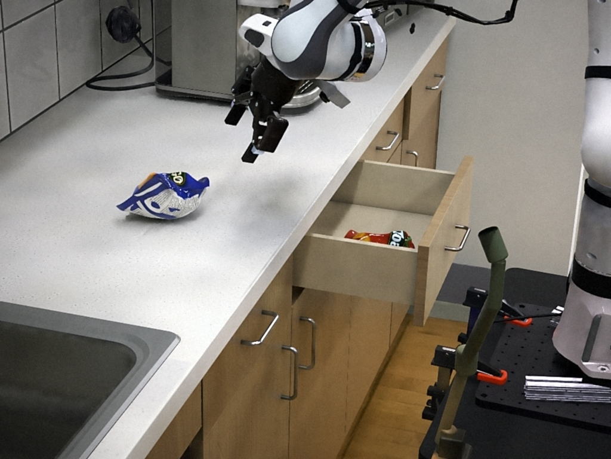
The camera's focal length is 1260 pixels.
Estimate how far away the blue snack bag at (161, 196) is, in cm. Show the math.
Actual size ≈ 7.3 cm
Edge pixels: (160, 218), (164, 173)
Apparent size = √((164 - 160)² + (218 - 173)²) = 45 px
Distance from the camera = focal length · actual size / apparent size = 1260 · 7.3 / 45 = 204.4 cm
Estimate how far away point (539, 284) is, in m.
2.108
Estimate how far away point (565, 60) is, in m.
3.262
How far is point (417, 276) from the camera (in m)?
2.127
